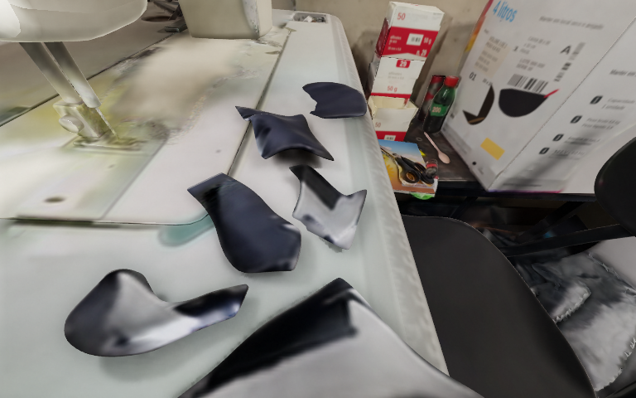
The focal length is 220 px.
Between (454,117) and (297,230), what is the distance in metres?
0.70

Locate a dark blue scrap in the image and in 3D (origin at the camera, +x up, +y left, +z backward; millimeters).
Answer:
(272,126), at (49, 30, -148)

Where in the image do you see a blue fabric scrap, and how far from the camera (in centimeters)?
(257, 226), 10.5 centimeters

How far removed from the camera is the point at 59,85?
13.3 centimetres

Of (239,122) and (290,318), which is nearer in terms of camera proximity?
(290,318)

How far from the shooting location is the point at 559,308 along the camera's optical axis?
18.94 inches

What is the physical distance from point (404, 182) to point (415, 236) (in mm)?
123

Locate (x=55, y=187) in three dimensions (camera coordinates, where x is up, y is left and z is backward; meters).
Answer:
(0.006, 0.149, -0.125)

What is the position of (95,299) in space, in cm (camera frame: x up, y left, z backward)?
(-3.4, 7.5, -7.5)

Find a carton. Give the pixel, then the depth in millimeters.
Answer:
(409, 24), 502 millimeters

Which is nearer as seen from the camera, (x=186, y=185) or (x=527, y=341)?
(x=186, y=185)

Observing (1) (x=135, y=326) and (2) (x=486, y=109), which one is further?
(2) (x=486, y=109)

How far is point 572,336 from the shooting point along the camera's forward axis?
423mm

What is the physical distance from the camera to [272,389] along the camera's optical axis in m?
0.07

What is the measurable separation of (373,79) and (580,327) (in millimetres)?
693

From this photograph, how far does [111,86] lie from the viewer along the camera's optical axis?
21.4 centimetres

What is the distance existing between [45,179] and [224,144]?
100 mm

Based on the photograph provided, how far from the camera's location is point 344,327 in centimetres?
7.4

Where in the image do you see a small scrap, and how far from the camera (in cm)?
(147,319), 7.7 cm

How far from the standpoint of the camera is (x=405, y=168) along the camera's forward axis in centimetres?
51.6

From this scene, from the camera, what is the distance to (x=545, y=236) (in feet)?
2.38
